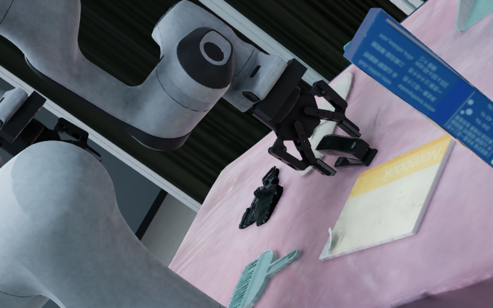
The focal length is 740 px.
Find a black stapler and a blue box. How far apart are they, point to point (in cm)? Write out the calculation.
Black stapler: pixel (351, 149), depth ≈ 108.9 cm
Blue box: pixel (422, 82), depth ≈ 67.3 cm
Gap in the image plane ≈ 5.9 cm
Depth gap = 108.9 − 67.3 = 41.6 cm
Total distance = √(gap in the image plane² + depth gap²) = √(5.9² + 41.6²) = 42.0 cm
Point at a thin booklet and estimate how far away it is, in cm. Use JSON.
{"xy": [383, 194], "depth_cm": 96.3}
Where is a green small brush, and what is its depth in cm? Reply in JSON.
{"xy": [260, 267], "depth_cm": 120.7}
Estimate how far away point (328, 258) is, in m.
1.00
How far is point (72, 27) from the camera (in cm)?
90.4
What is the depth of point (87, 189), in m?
0.61
